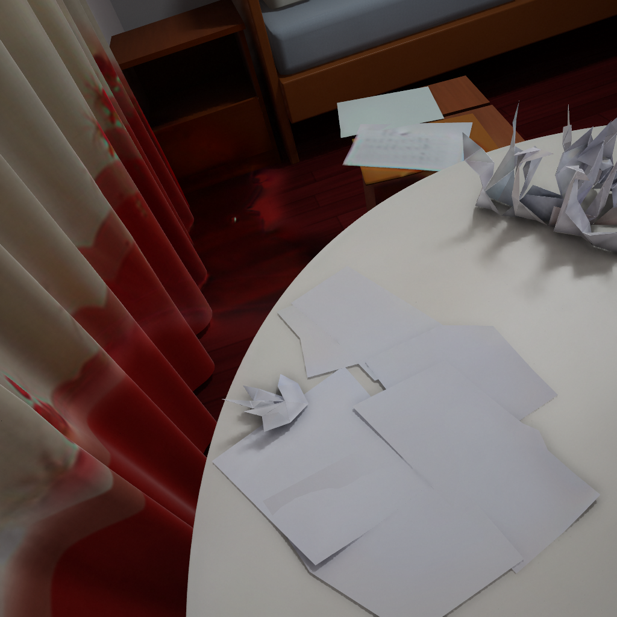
> I'd like the distance from the camera to the point at (407, 563). I need it in inches. No need to be exact. Spell it out.
Eleven inches.
> Estimate how far from the lens the white sheet seen at (410, 100) is. I need it in inches. No need to be exact. Spell it out.
Forty-nine inches.
> The point at (138, 352) is how far from the camera in inches? No need to be exact. Spell it out.
Thirty-five inches.
> From the camera, how far is the point at (325, 8) in inches? No need to be exact. Spell it out.
Sixty-seven inches.
